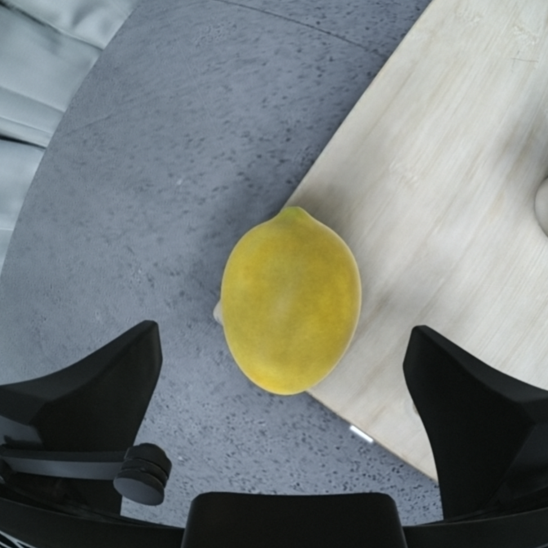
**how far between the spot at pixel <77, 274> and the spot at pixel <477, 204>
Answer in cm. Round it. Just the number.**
31

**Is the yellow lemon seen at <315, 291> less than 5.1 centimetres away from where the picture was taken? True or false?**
False.

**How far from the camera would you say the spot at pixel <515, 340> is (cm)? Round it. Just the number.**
15

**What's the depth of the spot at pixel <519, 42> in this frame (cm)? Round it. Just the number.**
14

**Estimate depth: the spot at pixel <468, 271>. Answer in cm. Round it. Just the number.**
16

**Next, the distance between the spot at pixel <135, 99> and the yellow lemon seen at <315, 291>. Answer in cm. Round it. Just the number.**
25

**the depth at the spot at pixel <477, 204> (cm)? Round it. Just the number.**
16

